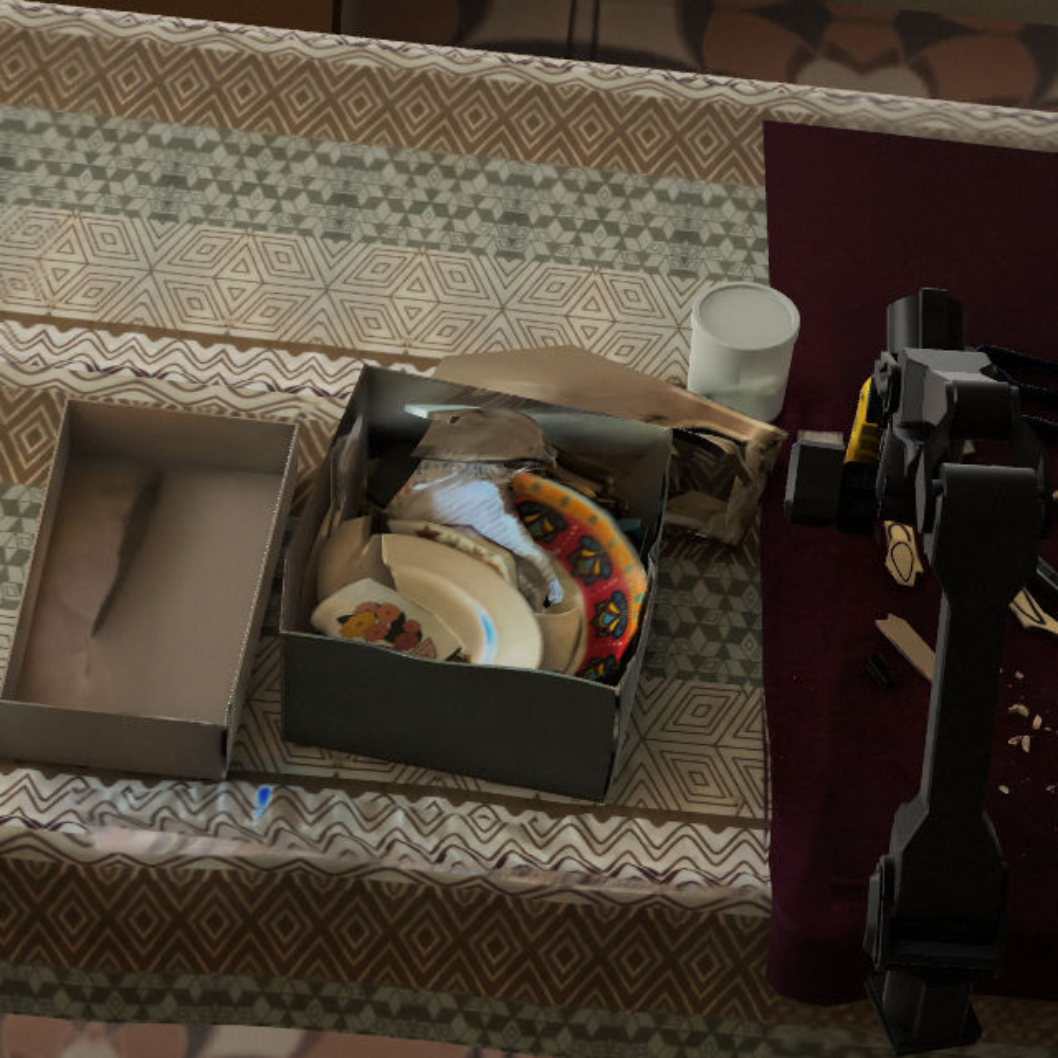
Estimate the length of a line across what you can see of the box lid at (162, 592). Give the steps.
Actual span ≈ 18.0 cm
Endpoints: (28, 562), (264, 616)
Span in pixels = sqrt((264 - 28)^2 + (616 - 562)^2) = 242 px
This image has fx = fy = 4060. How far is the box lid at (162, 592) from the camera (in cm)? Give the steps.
Distance = focal length * actual span / span in pixels = 4060 * 18.0 / 242 = 302.0 cm
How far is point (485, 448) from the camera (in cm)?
298.3
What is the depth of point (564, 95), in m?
3.53
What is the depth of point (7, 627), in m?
2.98
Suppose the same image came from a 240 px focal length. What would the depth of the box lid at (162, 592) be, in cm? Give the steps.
Distance = focal length * actual span / span in pixels = 240 * 18.0 / 242 = 17.9 cm
